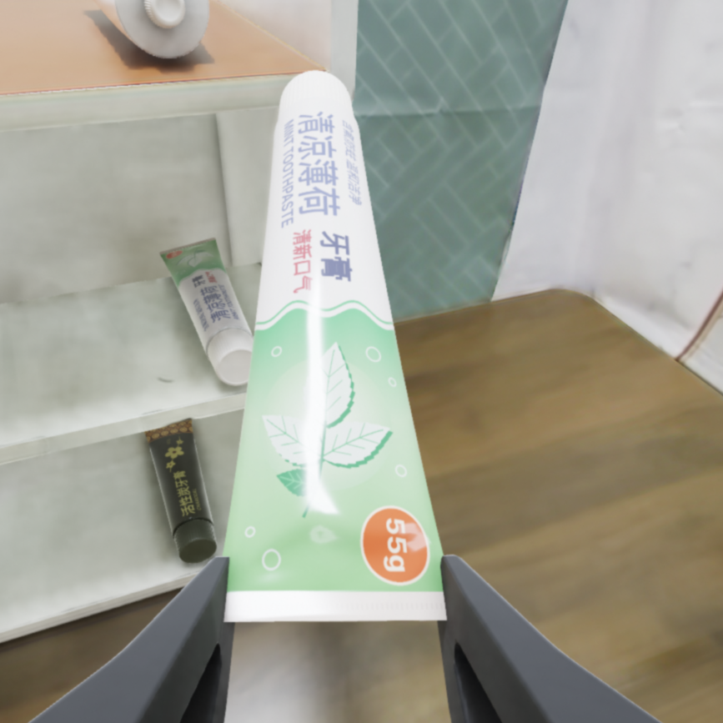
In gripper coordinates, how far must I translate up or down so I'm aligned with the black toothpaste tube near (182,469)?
16.9 cm down.
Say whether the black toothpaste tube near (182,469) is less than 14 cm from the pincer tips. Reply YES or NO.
NO.
